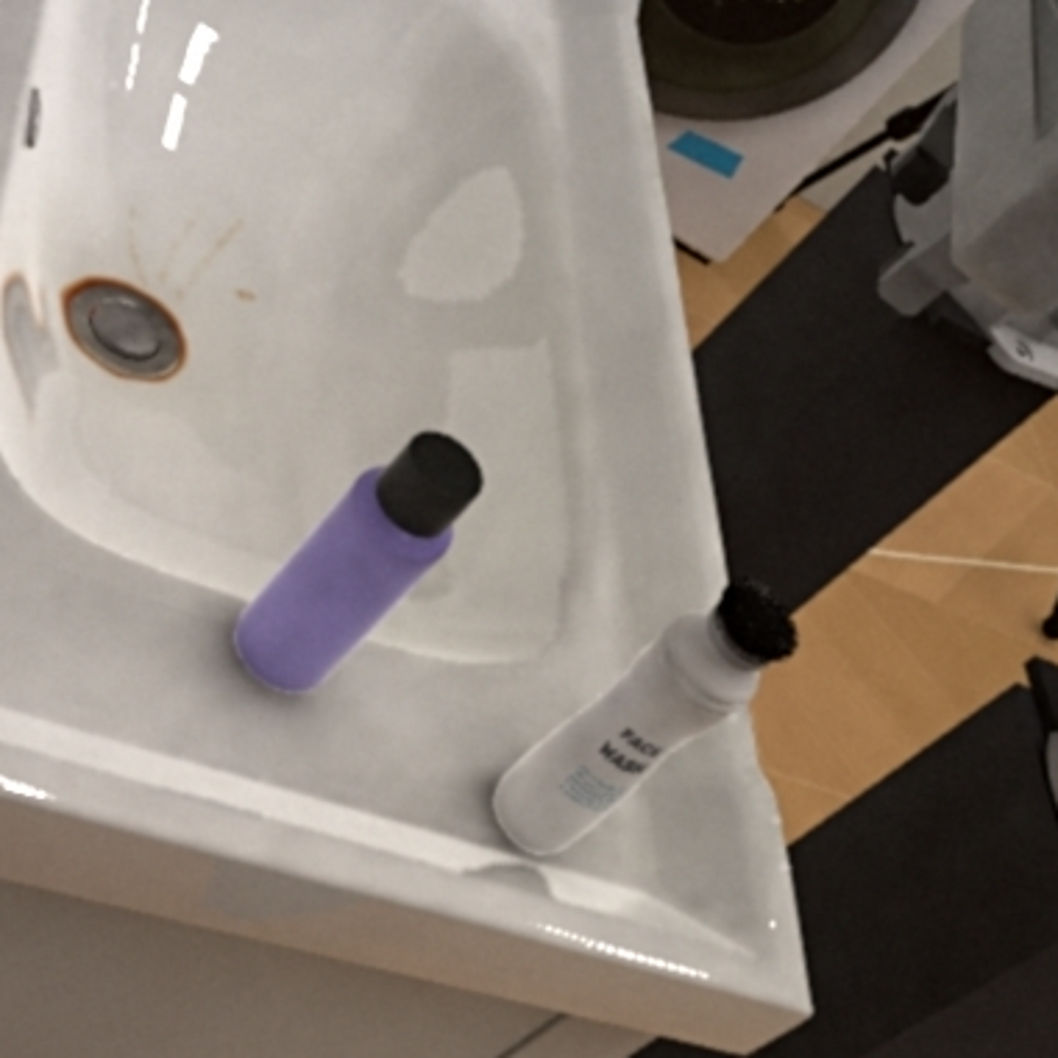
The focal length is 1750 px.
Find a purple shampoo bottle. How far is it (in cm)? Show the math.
Location: (377, 569)
Opposite edges: (296, 548), (378, 624)
Apparent size = sqrt((378 - 296)^2 + (624 - 548)^2) = 112 px
Actual size: about 4.0 cm
Depth = focal length * actual size / apparent size = 1750 * 4.0 / 112 = 62.5 cm
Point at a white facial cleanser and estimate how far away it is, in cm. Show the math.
Location: (605, 761)
Opposite edges: (589, 704), (651, 772)
Apparent size = sqrt((651 - 589)^2 + (772 - 704)^2) = 92 px
Actual size: about 3.4 cm
Depth = focal length * actual size / apparent size = 1750 * 3.4 / 92 = 64.7 cm
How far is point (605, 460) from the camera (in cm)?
86.7
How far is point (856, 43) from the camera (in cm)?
231.7
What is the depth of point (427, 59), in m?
1.068
